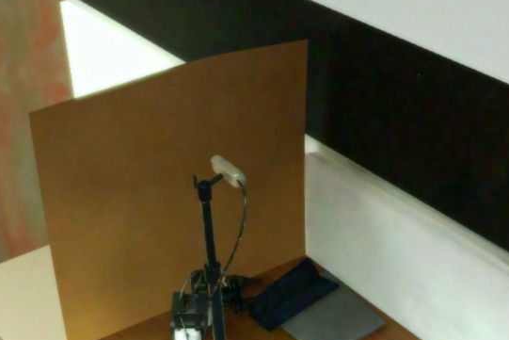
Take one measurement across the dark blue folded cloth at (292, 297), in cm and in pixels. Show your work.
Actual size ≈ 12.1 cm
Endpoints: (278, 278), (302, 310)
Size in the image = √((302 − 278)² + (310 − 278)²) = 40 px
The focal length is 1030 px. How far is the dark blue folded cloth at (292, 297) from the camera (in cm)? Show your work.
Distance = focal length × actual size / size in the image = 1030 × 12.1 / 40 = 311.6 cm
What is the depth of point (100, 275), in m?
2.866
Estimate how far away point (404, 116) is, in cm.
260.3
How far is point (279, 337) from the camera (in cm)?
289.3
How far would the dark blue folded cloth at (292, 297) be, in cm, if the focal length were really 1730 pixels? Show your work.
Distance = focal length × actual size / size in the image = 1730 × 12.1 / 40 = 523.3 cm
